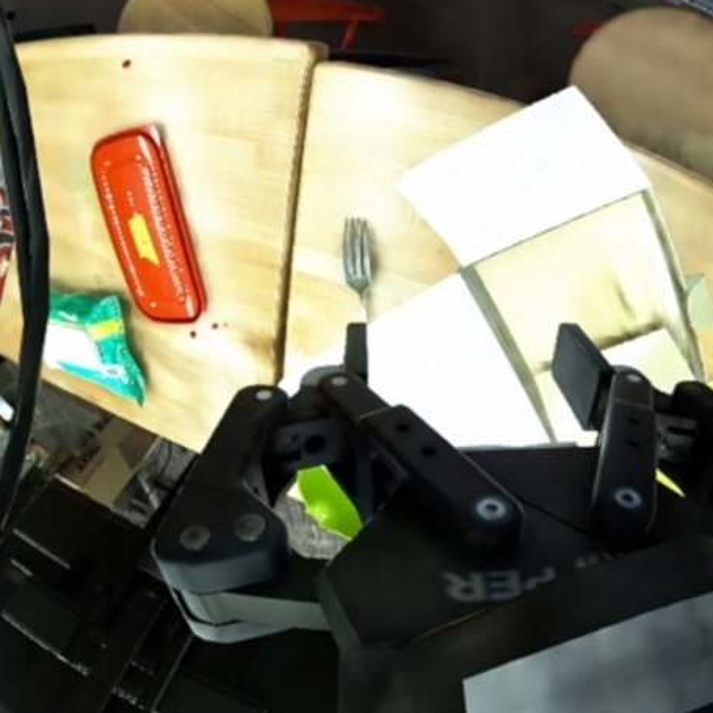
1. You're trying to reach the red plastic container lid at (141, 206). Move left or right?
left
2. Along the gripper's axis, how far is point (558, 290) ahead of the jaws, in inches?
3.3
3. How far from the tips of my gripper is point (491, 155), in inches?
3.1
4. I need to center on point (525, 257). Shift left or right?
right
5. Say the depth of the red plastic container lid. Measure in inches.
17.8
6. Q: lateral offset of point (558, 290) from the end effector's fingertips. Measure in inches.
right 2.8
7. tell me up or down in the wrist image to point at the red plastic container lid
up
